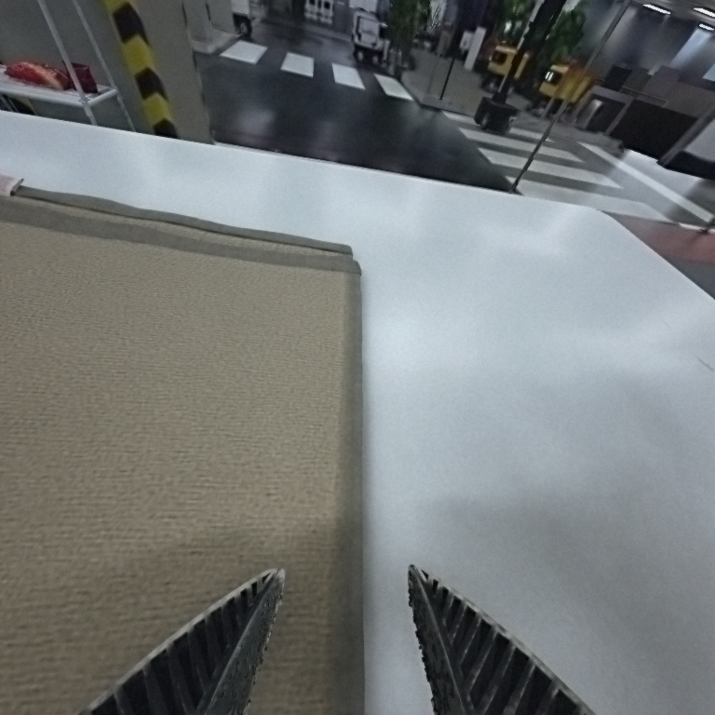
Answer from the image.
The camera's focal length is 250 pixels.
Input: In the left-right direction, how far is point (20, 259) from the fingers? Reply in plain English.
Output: The TCP must translate sideways to align with point (20, 259), by 8.0 inches left.
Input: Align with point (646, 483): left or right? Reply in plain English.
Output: Relative to my fingers, point (646, 483) is on my right.
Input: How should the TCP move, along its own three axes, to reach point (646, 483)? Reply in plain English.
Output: The hand-frame displacement from the fingertips to point (646, 483) is 7.1 inches right, 0.8 inches down and 2.7 inches forward.
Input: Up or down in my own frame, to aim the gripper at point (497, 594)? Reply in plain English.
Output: In the gripper frame, pointing straight at point (497, 594) requires the gripper to move down.
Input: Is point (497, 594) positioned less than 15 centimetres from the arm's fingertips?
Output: yes
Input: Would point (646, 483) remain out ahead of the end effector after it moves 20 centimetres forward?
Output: no
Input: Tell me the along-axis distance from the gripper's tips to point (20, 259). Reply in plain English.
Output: Along the gripper's pointing direction, point (20, 259) lies ahead of the fingertips by 3.7 inches.
